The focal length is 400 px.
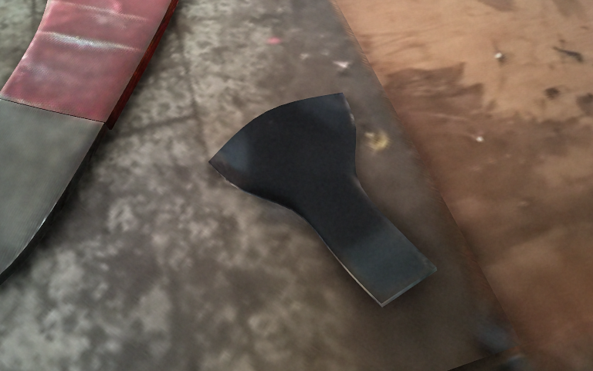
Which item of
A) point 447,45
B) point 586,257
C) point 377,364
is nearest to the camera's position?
point 377,364

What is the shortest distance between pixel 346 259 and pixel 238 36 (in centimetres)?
11.0

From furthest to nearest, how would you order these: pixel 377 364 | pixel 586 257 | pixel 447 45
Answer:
pixel 447 45
pixel 586 257
pixel 377 364

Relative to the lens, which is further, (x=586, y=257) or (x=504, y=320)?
(x=586, y=257)

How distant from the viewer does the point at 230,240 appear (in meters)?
0.130

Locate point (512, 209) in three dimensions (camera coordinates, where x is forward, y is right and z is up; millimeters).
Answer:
(146, 80, -9)

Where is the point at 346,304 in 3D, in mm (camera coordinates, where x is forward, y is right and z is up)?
(119, 15, -36)

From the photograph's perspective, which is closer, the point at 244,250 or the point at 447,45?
the point at 244,250

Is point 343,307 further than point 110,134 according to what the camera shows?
No

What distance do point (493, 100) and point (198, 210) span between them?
0.429 ft

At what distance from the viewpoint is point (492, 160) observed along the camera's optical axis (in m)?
0.156

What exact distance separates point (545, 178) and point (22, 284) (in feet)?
0.613

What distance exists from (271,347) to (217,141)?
2.96 inches

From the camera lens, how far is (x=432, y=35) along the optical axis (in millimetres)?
189

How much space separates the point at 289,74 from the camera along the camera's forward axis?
0.532 feet

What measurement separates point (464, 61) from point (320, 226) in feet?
0.363

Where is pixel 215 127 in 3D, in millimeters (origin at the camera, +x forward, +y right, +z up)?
(151, -31, 22)

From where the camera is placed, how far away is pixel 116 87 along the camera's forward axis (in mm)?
154

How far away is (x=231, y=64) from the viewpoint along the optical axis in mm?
166

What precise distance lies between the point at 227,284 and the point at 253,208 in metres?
0.027

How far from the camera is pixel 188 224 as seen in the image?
133 mm

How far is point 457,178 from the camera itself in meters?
0.153

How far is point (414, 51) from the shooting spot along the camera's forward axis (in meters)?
0.185
